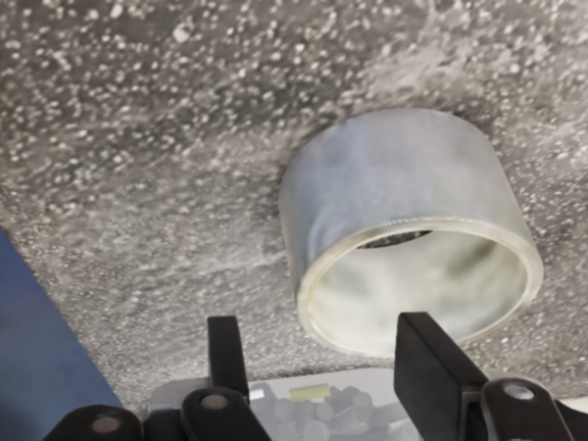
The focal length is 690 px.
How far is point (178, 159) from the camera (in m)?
0.25
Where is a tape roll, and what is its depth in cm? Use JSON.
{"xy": [481, 265], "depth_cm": 25.8}
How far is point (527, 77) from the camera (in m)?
0.23
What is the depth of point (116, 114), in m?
0.23
